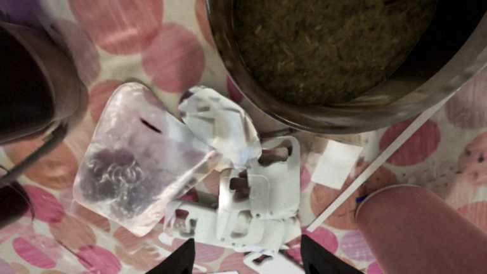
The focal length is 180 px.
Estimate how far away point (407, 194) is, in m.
0.153
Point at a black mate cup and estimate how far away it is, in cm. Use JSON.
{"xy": [455, 54], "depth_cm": 5.1}
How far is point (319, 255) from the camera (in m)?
0.090
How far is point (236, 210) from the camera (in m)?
0.181
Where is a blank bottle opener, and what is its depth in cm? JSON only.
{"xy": [274, 195], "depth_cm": 17.3}
